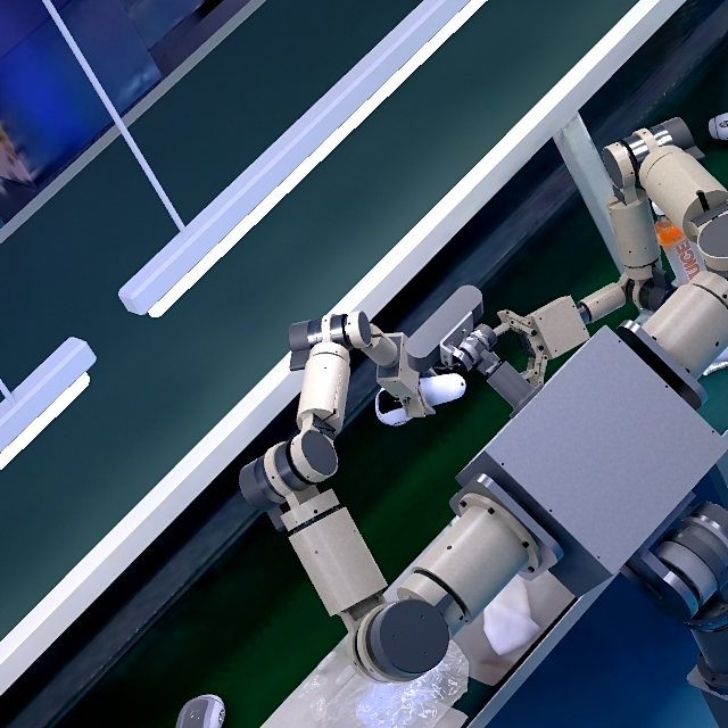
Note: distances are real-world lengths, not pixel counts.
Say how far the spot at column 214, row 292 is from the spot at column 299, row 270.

about 0.5 feet

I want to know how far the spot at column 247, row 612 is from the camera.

about 14.5 feet

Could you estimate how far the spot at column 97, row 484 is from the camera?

about 13.0 feet

